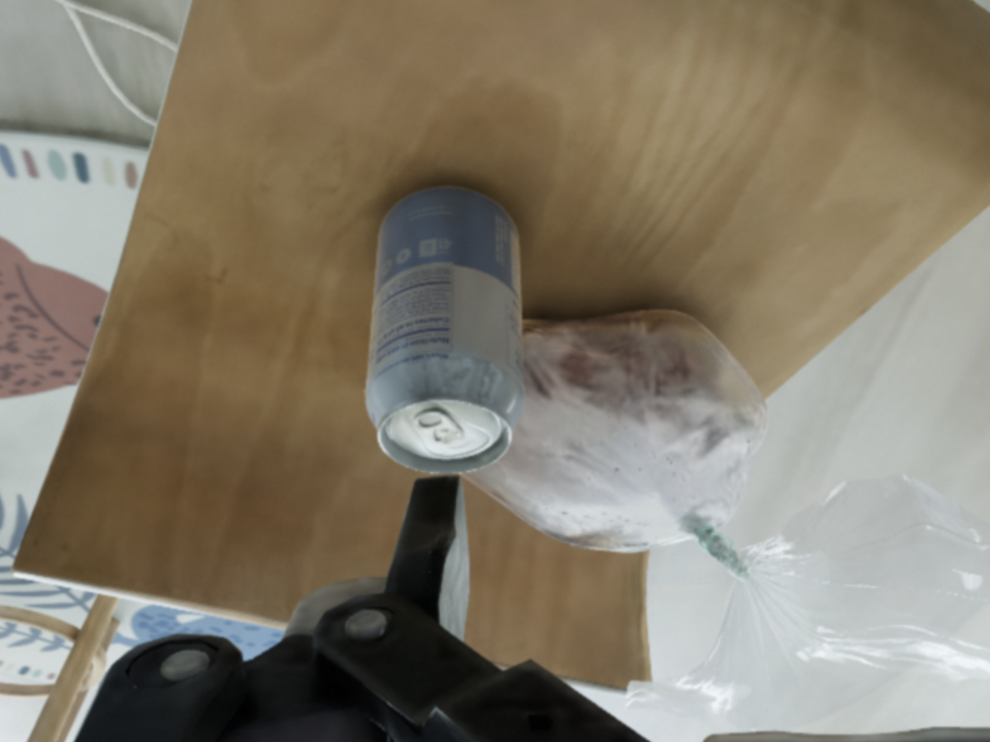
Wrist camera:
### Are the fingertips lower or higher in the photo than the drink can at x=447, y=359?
The fingertips are lower in the photo.

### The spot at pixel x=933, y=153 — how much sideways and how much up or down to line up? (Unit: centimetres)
Move 14.3 centimetres right and 1.6 centimetres up.

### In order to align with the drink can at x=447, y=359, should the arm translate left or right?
The drink can at x=447, y=359? left.

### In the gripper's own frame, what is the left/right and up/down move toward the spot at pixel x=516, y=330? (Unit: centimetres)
Go 4.2 centimetres left and 5.1 centimetres down.

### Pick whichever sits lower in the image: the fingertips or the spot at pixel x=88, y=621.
In the image, the spot at pixel x=88, y=621 appears lower than the fingertips.

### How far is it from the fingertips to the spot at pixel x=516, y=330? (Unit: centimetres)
About 26.1 centimetres.

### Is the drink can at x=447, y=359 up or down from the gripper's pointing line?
Move down.

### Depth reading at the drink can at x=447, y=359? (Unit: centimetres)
38.8 centimetres or so.

